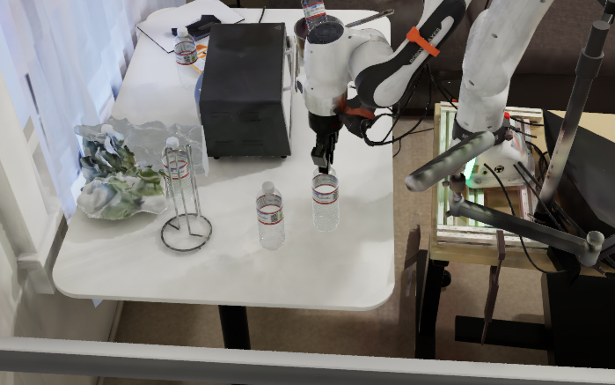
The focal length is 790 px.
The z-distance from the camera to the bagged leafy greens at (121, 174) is six feet.
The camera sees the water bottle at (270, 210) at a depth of six feet.
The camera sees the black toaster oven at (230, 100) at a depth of six feet.
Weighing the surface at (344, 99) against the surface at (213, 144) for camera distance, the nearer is the surface at (344, 99).
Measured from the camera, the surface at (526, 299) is nine feet away.
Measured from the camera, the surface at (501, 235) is six feet away.
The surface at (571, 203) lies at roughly six feet from the camera.
